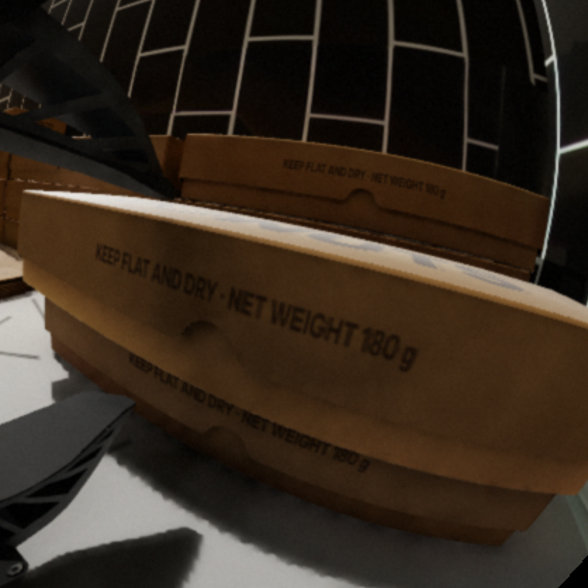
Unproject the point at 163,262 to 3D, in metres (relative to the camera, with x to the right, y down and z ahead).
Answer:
(-0.040, -0.009, 0.091)

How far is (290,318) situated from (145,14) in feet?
1.61

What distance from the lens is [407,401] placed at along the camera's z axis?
0.07m

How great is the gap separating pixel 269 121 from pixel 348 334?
287mm

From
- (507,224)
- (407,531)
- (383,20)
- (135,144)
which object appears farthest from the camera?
(383,20)

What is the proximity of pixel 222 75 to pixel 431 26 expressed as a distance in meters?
0.24

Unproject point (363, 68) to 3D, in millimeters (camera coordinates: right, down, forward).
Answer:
(81, -222, 259)

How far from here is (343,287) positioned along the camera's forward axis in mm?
75

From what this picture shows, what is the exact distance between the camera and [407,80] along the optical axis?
25.3 cm

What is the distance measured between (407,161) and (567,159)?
173 millimetres

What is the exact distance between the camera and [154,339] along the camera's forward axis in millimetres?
102

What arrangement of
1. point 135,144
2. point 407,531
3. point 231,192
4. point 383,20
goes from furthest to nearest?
1. point 383,20
2. point 231,192
3. point 407,531
4. point 135,144

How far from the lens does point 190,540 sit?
0.09 meters

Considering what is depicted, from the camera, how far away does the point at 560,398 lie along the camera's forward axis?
6.0 centimetres

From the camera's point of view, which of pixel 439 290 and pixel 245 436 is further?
pixel 245 436

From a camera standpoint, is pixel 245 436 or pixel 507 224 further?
pixel 507 224

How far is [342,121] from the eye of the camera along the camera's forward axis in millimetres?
277

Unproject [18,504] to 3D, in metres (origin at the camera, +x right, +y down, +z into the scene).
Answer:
(-0.067, 0.059, 0.047)

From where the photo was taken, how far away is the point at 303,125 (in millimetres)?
286

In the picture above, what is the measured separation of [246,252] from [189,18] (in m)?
0.41

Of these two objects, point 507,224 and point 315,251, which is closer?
point 315,251

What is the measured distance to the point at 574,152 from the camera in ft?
0.58

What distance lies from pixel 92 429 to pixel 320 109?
317mm
